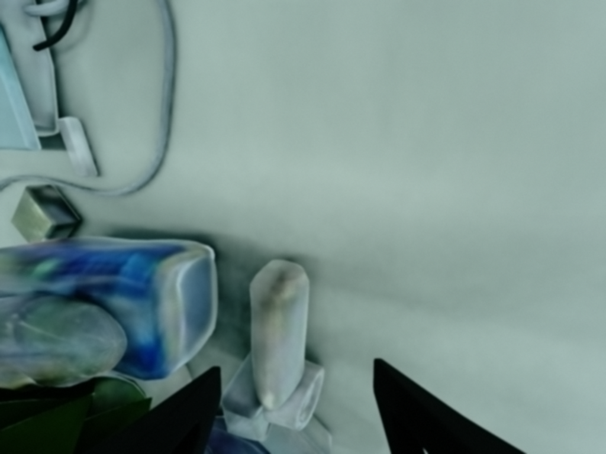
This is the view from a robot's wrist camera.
How much should the claw move across and up or down to aim at the point at 414,304? Report lengths in cm. Format: JSON Count right and up as positive.
Answer:
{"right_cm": 7.8, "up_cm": 0.3}
Gripper-to-shiny metallic cube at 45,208 alignment offset, please. Report lengths in cm. Format: JSON Positive means right and up.
Answer:
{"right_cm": -23.8, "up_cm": 6.9}
Give the lateral move that would center the gripper on the pale grey bar. Report lengths in cm. Format: JSON Use signs: + is right.
Answer:
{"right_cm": -18.4}
Project the fingertip-to-pale grey bar vector onto the approach axis: how long is it? Report lengths in cm. Format: JSON
Answer:
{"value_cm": 8.9}
If I wanted my jaws lined up with the point at 183,238, how far would I slide sideways? Report lengths in cm. Format: JSON Positive means right.
Answer:
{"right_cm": -10.3}
Relative to my fingertips, how far to the side is the point at 482,316? Report lengths in cm. Format: JSON Count right as positive.
Answer:
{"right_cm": 11.6}
